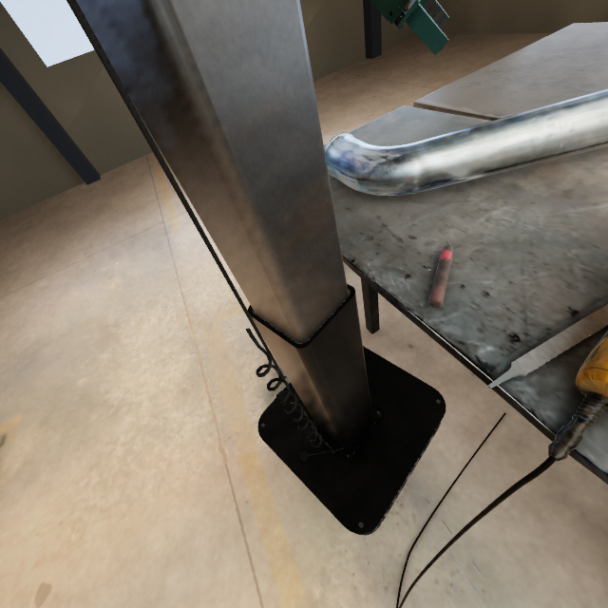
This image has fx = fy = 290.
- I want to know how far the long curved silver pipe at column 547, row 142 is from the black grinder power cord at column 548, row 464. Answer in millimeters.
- 547mm
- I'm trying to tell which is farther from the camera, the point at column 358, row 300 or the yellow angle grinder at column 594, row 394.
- The point at column 358, row 300
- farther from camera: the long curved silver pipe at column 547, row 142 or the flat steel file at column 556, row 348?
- The long curved silver pipe
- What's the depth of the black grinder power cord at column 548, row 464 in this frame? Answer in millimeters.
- 288mm
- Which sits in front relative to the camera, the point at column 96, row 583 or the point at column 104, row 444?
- The point at column 96, row 583
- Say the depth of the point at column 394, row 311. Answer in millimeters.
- 1574mm
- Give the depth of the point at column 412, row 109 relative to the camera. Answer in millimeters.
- 935mm
